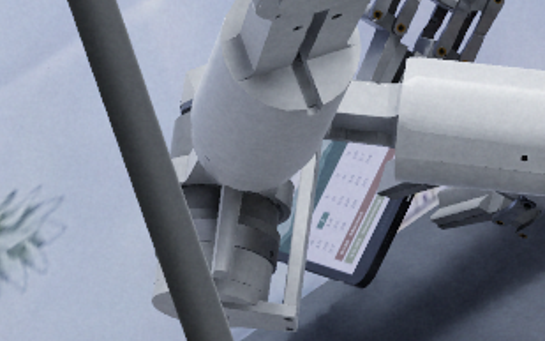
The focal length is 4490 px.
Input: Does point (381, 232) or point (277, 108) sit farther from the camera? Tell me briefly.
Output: Point (381, 232), I'd say.
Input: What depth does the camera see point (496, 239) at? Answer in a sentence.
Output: Point (496, 239) sits about 3.14 m away.
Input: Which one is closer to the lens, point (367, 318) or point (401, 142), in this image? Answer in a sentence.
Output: I'd say point (401, 142).
